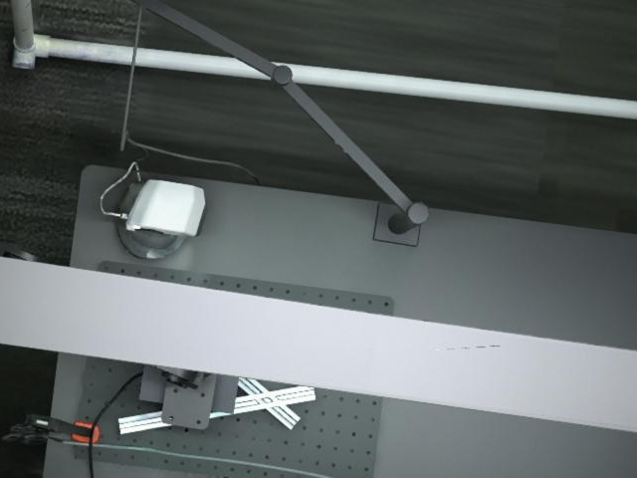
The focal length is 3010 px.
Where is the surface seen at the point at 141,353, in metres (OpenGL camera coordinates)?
(-0.159, -0.103, -2.708)

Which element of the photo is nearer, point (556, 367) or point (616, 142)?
point (556, 367)

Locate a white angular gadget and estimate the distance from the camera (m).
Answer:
(169, 218), 4.399 m

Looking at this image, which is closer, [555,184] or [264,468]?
[264,468]

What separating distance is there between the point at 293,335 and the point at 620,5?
2957 millimetres

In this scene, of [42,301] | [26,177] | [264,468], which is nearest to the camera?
[42,301]

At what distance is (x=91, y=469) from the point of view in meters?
4.57

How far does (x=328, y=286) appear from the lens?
462.2 cm

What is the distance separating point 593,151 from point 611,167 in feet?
0.14

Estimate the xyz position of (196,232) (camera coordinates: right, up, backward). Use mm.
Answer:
(-180, 10, -4451)

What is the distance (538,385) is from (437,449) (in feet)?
6.24

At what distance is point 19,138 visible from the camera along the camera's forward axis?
18.010 feet

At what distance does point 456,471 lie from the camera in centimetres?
461.8

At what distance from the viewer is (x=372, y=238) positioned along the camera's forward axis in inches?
182.23

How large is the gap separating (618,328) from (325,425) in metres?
0.48

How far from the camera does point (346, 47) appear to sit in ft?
18.16

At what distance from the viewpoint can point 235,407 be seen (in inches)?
179.99

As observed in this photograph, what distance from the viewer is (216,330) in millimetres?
2716
